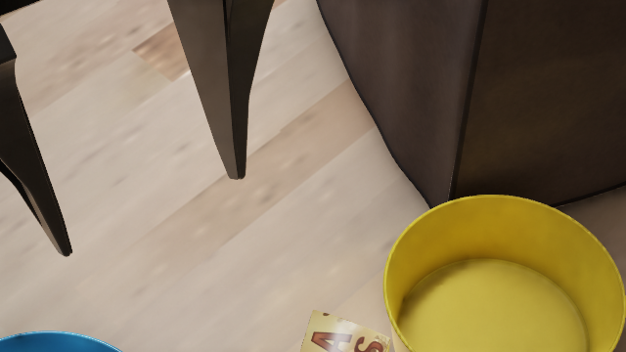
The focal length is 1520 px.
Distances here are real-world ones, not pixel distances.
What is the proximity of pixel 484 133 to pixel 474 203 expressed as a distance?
0.043 metres

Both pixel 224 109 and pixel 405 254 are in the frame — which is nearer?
pixel 224 109

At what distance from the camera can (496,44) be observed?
2.234ft

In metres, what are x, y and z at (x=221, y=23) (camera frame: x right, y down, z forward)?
(-0.028, -0.046, 0.462)

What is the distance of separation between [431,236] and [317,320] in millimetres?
156

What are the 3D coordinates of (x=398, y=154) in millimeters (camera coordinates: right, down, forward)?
(46, -11, 819)

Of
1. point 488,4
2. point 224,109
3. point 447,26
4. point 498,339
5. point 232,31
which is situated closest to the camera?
point 232,31

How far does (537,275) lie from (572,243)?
0.033 metres

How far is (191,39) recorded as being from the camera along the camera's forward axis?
50.1 centimetres

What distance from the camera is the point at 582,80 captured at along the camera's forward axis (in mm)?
725

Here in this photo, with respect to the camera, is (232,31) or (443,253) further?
(443,253)

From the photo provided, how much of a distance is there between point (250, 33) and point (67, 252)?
0.095 metres

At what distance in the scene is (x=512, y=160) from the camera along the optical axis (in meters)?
0.762

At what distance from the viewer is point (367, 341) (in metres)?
0.610

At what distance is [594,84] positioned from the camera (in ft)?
2.399

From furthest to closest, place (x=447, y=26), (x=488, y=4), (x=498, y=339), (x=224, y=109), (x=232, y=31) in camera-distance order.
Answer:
(x=498, y=339) > (x=447, y=26) > (x=488, y=4) > (x=224, y=109) > (x=232, y=31)

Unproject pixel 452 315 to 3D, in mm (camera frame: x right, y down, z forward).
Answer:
(70, 70, 762)

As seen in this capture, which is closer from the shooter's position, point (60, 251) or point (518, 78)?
point (60, 251)

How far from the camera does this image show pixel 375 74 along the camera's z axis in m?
0.821

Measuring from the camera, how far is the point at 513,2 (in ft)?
2.178

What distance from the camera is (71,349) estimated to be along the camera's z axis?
70.1cm

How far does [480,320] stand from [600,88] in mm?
130

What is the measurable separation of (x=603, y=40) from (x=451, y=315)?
0.159m
